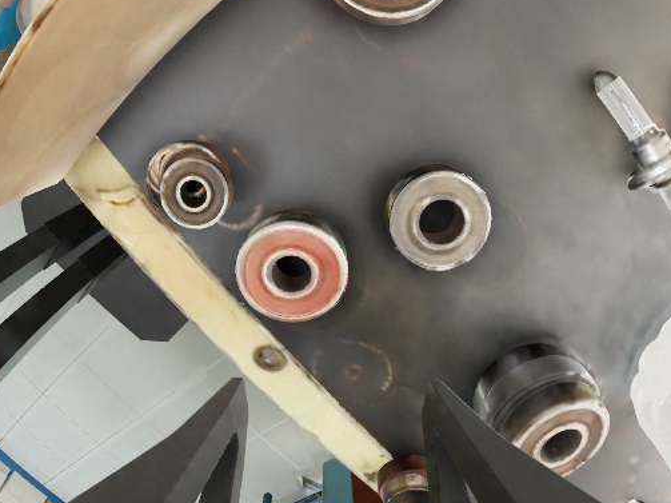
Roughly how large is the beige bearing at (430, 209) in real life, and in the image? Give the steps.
True size ≈ 3.6 cm
Opposite edges: (399, 178), (474, 254)
Size in the image = √((474 − 399)² + (254 − 178)²) = 107 px
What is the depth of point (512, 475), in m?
0.06
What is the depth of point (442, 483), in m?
0.10
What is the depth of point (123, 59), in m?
0.09
